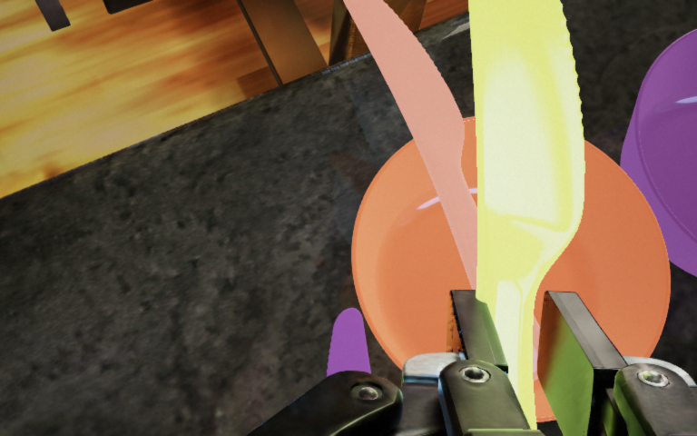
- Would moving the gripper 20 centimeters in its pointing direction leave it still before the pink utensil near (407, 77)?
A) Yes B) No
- B)
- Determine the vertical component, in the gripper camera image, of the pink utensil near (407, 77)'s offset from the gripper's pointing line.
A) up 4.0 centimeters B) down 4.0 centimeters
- A)
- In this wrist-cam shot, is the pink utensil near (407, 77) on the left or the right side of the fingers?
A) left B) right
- A)
